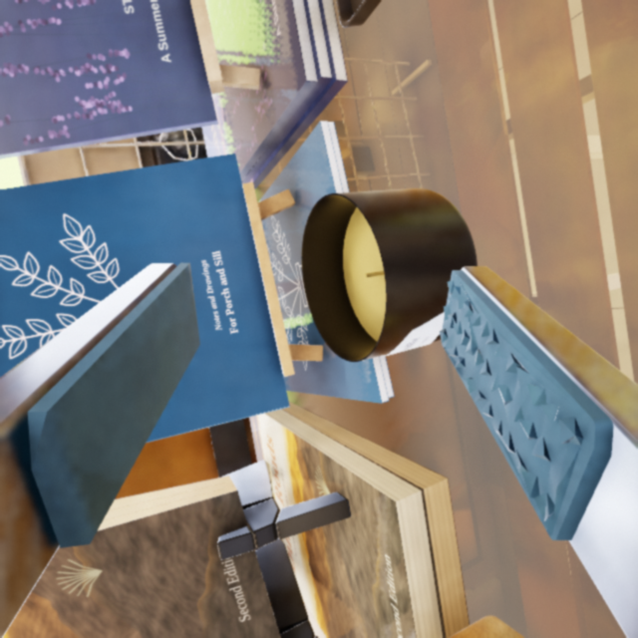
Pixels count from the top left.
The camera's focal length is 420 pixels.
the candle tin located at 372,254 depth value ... 17.3 centimetres
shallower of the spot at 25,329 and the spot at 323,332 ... the spot at 323,332
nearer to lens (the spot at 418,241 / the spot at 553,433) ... the spot at 553,433
